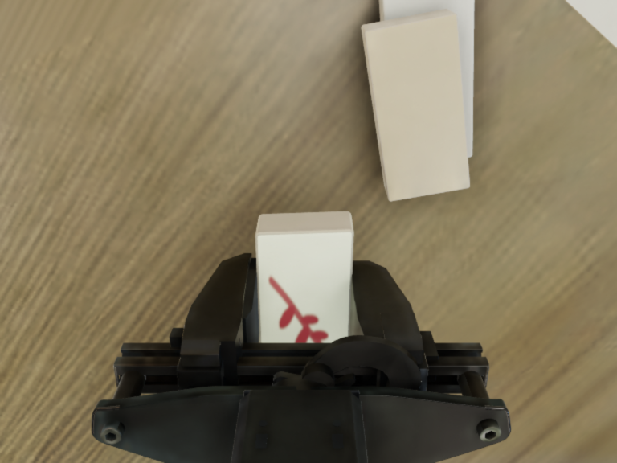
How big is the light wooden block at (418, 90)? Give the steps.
Real size ≈ 6.1 cm
Opposite edges: (408, 16), (434, 193)
Size in the image = sqrt((434 - 408)^2 + (193 - 16)^2) = 179 px
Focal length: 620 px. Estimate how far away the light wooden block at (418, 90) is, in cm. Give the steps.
Distance = focal length * real size / size in the image = 620 * 6.1 / 179 = 21.1 cm
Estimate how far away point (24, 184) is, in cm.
24.9
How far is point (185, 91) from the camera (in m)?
0.23
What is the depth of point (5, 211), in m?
0.26
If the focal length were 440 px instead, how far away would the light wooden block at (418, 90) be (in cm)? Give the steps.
Distance = focal length * real size / size in the image = 440 * 6.1 / 179 = 15.0 cm
